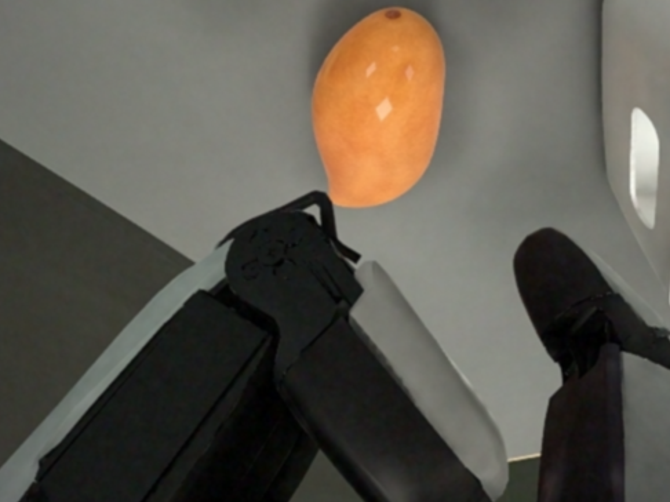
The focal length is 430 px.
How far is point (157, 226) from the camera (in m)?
0.324
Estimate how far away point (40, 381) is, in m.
0.410
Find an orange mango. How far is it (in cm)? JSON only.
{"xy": [393, 86], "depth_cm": 18.2}
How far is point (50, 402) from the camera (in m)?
0.408
